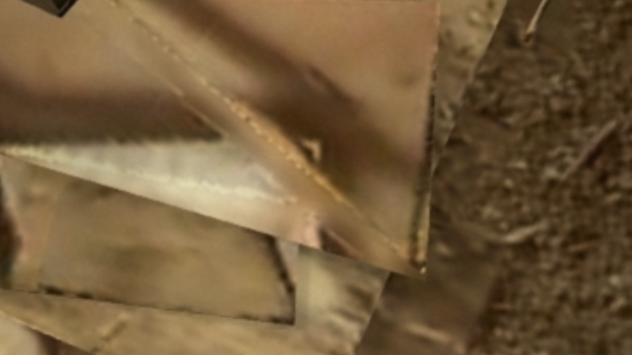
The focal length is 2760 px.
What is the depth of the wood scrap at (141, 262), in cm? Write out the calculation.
True size ≈ 2.6 cm
Edge pixels: (132, 304), (156, 200)
Apparent size = √((156 - 132)² + (304 - 200)²) = 107 px
Depth = focal length · true size / apparent size = 2760 · 2.6 / 107 = 67.1 cm
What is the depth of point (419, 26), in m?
0.67
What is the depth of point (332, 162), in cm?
66.7
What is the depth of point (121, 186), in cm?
66.6
